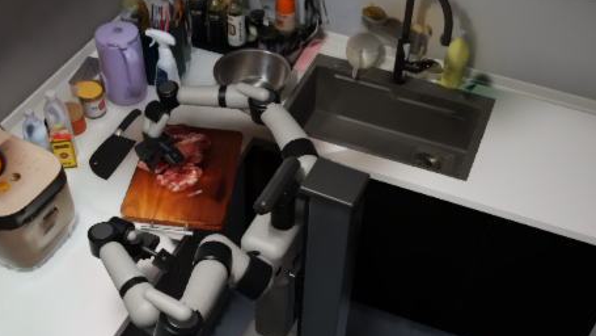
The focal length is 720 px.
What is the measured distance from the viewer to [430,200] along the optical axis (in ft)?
7.313

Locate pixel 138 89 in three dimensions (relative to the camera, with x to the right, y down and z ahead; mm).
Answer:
(-526, -257, 2362)

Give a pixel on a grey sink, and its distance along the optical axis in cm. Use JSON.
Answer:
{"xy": [318, 112], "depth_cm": 273.0}

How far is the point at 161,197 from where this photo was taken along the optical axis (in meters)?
2.078

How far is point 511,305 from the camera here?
2.414 meters

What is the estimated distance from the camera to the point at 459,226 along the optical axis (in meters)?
2.259

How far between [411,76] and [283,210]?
1.080m

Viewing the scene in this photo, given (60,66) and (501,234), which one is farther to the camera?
(60,66)

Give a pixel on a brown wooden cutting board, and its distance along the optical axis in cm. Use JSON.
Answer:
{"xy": [153, 209], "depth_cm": 204.4}

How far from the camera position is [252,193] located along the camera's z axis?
8.264ft

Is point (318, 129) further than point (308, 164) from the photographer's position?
Yes

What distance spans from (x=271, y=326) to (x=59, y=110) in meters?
0.867

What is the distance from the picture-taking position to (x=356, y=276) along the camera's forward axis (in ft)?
8.592

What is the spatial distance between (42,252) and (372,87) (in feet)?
4.150

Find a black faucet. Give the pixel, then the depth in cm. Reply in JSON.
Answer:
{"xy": [405, 54], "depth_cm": 243.8}

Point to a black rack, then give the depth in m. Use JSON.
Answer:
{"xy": [299, 41], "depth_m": 2.627}

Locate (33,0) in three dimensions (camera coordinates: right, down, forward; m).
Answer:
(-0.823, -0.519, 2.231)

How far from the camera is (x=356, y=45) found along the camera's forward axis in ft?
8.258

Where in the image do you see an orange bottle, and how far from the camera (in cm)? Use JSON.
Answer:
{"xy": [282, 13], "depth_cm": 256.3}

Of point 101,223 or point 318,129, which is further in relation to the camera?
point 318,129

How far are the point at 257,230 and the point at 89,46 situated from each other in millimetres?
1214

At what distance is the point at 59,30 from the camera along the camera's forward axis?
239.8cm
